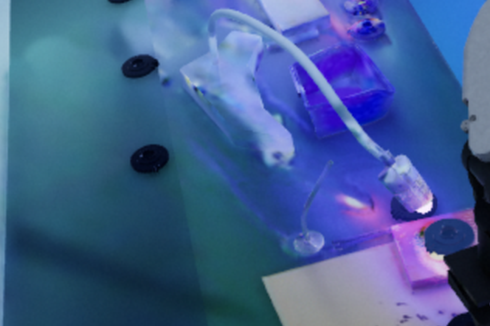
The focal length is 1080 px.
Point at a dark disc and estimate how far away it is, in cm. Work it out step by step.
Location: (458, 238)
Opposite edges: (425, 237), (474, 237)
Apparent size = 474 - 425 = 49 px
Physical size ≈ 5.3 cm
Distance from the camera = focal length · physical size / apparent size = 1080 · 5.3 / 49 = 116.8 cm
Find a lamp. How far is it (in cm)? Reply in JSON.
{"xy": [407, 177], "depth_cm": 114.9}
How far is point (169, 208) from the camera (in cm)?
140.2
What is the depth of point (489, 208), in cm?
96.2
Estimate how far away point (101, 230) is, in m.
1.404
